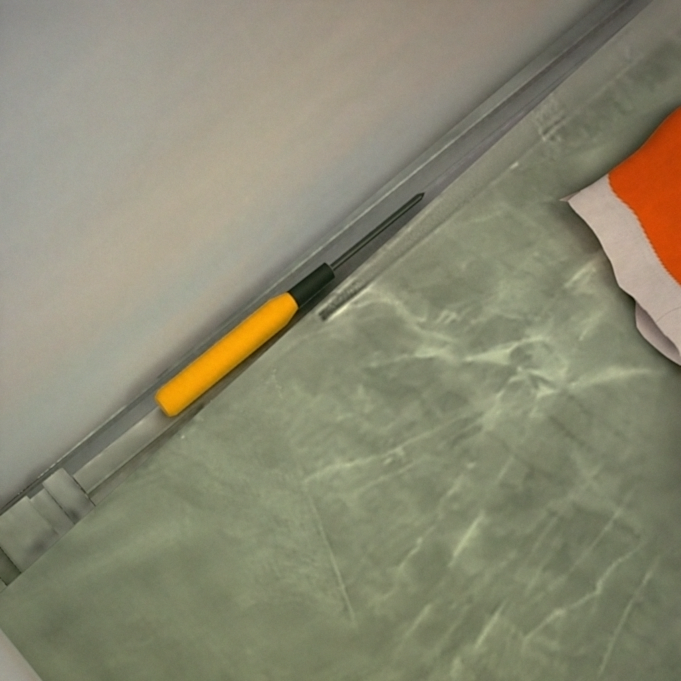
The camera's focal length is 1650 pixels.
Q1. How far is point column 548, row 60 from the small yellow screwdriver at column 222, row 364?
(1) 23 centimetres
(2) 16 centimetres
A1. (1) 23 centimetres

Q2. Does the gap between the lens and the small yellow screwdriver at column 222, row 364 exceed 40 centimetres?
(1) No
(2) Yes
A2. (2) Yes

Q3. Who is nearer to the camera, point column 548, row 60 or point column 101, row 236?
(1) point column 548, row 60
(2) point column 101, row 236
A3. (2) point column 101, row 236

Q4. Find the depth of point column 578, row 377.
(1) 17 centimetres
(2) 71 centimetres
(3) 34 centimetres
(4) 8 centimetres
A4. (2) 71 centimetres

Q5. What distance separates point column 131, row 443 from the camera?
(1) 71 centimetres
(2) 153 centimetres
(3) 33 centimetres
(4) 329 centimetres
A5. (1) 71 centimetres

